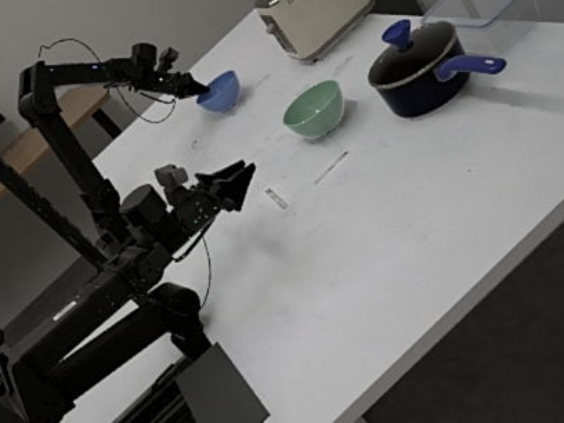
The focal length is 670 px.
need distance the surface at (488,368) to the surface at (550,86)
86.3 centimeters
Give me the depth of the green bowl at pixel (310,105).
138.4 centimeters
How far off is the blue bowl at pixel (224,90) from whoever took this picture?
170.5 centimeters
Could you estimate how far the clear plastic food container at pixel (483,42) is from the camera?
114.4 centimeters
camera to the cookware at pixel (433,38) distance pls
113.4 centimeters
